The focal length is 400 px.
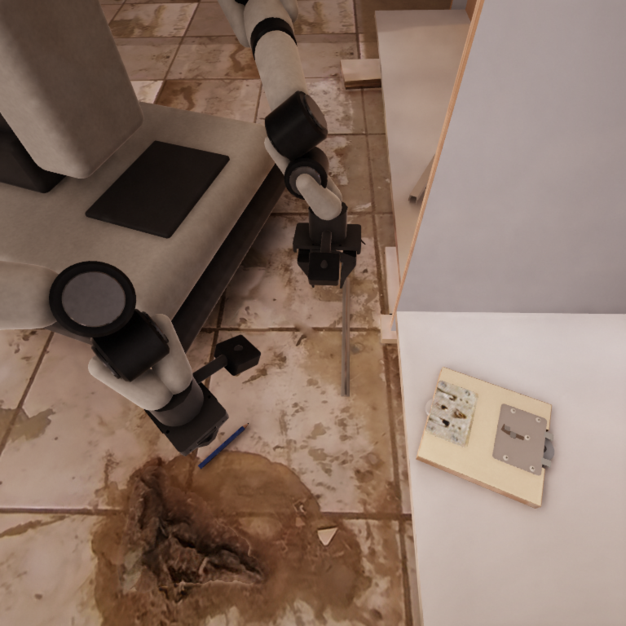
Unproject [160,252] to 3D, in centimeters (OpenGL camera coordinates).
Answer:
(-21.7, 8.6, -56.5)

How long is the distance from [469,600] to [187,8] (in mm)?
1966

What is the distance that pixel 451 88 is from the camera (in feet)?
3.36

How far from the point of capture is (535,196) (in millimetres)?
446

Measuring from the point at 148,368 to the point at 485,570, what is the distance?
1.409ft

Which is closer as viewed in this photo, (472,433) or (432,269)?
(472,433)

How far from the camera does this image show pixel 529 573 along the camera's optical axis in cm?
44.4

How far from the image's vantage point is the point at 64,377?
0.68 metres

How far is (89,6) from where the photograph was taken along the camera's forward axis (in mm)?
497

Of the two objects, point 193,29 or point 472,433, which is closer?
point 472,433

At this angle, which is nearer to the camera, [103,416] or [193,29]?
[103,416]

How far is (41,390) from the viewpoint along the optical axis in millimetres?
666

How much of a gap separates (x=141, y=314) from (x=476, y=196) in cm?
37.9

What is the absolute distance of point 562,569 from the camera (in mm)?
445

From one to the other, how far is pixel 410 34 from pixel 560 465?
4.097 feet

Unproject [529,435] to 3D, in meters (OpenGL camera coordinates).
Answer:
(0.279, -0.158, -0.512)

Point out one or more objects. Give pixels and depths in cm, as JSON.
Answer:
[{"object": "board offcut", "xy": [370, 70], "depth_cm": 119.8}, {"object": "wooden board", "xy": [495, 450], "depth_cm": 50.3}, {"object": "grey metal rail", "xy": [345, 332], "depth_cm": 70.4}]

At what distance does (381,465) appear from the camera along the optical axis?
586 millimetres
